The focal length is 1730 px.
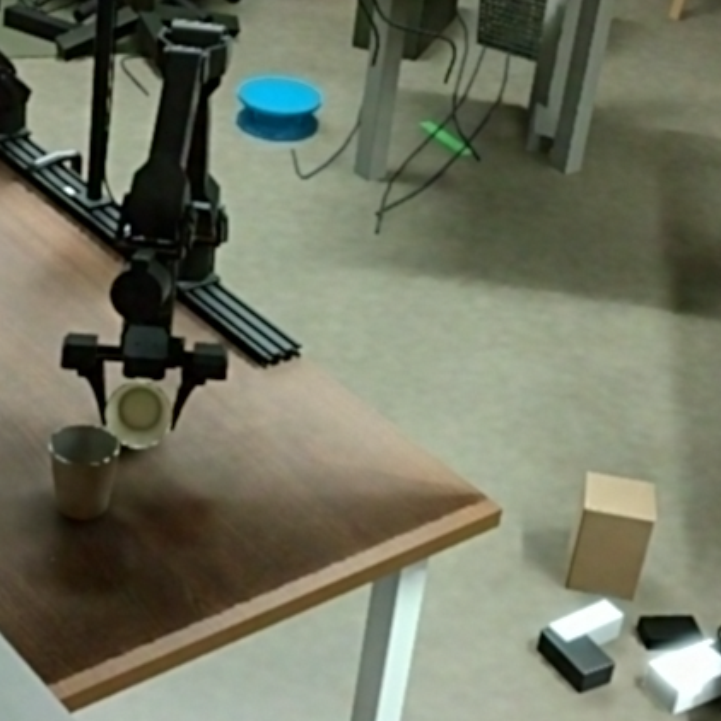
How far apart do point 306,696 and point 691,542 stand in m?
0.863

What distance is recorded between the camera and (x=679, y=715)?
2.822 m

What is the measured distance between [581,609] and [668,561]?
0.779 feet

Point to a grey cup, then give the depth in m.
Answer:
[79,496], 1.846 m

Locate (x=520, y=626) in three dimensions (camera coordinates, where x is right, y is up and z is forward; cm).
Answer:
(27.2, -45.3, 296.1)

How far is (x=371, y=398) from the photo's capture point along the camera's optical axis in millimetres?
3503

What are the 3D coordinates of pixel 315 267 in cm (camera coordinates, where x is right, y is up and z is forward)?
(-10.3, 21.1, 393.5)

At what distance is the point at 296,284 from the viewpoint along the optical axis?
12.663 ft

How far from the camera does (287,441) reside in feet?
6.721

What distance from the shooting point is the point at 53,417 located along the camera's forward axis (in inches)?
80.02

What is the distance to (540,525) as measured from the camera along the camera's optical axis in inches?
126.42

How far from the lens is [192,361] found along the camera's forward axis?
1945 mm

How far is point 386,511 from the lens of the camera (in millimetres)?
1956

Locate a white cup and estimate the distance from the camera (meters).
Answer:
[144, 421], 2.030 meters
